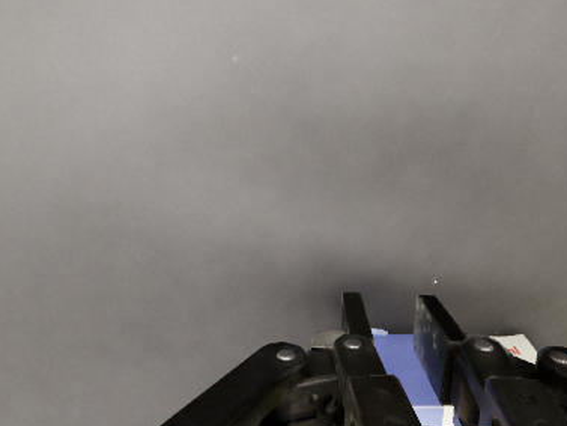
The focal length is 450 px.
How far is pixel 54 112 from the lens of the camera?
7.21 inches

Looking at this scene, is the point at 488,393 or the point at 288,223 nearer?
the point at 488,393

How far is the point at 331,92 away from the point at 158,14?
71mm

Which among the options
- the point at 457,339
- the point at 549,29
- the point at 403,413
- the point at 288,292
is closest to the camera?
the point at 403,413

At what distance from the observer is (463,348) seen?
0.393 ft

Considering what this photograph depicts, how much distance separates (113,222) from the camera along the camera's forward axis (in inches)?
7.68

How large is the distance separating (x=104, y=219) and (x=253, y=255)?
0.066m

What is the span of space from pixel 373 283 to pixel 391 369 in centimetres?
3.7

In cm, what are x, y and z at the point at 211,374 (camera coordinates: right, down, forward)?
(-3.4, 7.8, 21.4)

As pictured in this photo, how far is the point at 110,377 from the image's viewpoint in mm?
218

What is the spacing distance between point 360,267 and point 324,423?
0.087 m

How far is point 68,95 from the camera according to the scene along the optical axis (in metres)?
0.181

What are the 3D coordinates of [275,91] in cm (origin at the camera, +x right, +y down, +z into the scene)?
(-0.3, -4.7, 17.6)

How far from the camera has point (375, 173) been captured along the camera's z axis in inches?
7.19

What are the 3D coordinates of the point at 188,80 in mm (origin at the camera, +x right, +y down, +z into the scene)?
(-36, -51, 177)

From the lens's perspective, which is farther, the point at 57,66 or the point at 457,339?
the point at 57,66

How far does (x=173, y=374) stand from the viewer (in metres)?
0.215

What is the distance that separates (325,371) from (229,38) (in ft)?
0.408

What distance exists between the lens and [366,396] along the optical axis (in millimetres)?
91

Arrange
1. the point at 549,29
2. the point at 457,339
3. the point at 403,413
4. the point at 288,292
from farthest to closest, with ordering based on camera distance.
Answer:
the point at 288,292, the point at 549,29, the point at 457,339, the point at 403,413

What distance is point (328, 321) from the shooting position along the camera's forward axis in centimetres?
20.3

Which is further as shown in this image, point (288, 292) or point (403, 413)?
point (288, 292)

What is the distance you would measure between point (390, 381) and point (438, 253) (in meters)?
0.107
